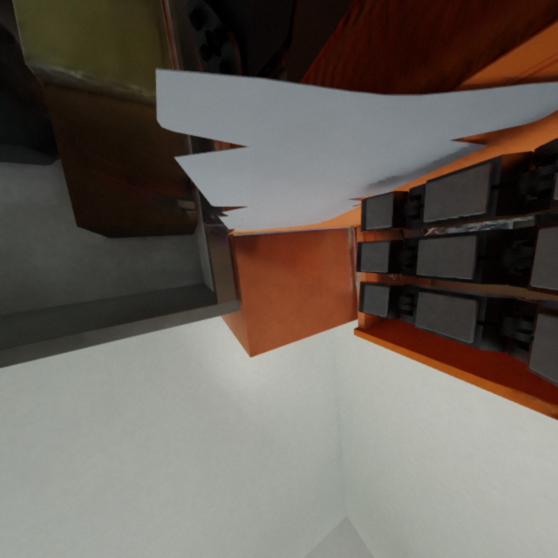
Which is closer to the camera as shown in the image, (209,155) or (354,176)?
(209,155)

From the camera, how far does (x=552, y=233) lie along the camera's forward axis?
0.078m

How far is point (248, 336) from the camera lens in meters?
0.438

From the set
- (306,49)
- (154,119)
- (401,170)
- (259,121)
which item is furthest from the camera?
(154,119)

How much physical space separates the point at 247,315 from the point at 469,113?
415 millimetres

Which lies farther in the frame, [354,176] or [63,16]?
[63,16]

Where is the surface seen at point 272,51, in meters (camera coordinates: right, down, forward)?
(-0.003, -0.090, 0.074)

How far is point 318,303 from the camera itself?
1.727 feet

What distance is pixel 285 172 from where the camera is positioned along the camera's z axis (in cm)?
12.0

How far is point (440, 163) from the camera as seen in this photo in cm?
13.4

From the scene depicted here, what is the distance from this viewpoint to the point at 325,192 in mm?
173

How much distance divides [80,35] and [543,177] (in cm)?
78.0

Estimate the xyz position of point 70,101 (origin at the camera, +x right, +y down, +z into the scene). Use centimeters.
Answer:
(-47.8, -40.6, 42.8)

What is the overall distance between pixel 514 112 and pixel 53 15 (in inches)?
30.59

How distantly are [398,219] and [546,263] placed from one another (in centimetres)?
8.5

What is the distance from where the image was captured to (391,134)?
0.091 metres

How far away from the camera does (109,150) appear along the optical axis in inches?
18.29

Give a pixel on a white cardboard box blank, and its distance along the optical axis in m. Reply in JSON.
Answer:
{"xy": [276, 174], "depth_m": 0.123}
